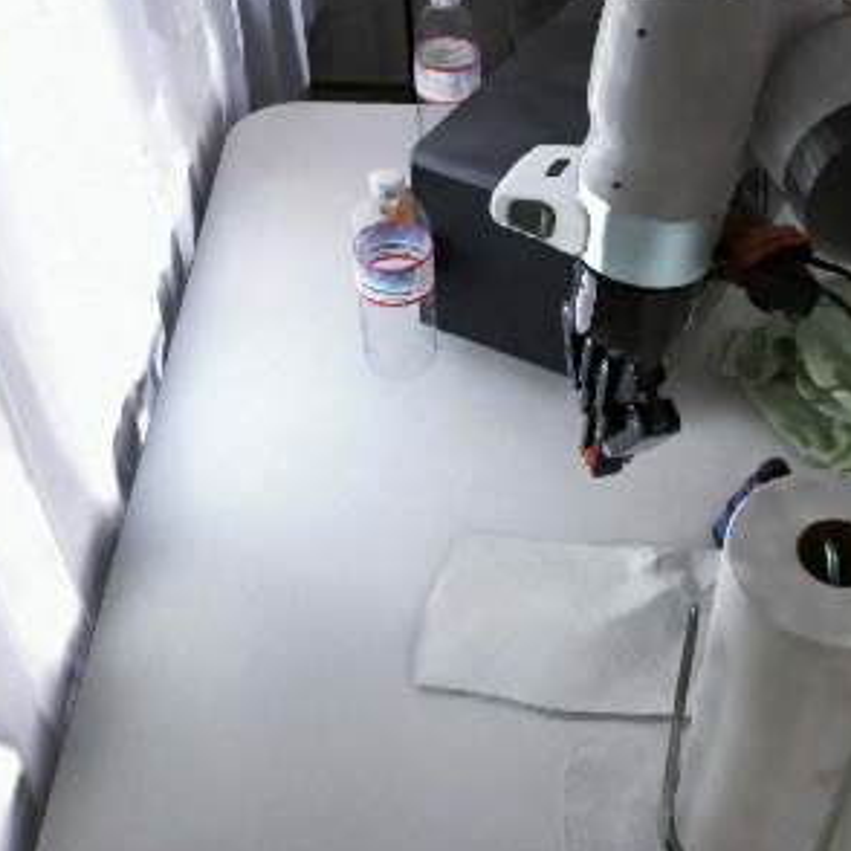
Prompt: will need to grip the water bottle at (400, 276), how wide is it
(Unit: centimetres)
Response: Approximately 6.1 cm.

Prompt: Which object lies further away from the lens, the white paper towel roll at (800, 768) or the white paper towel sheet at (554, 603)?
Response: The white paper towel sheet.

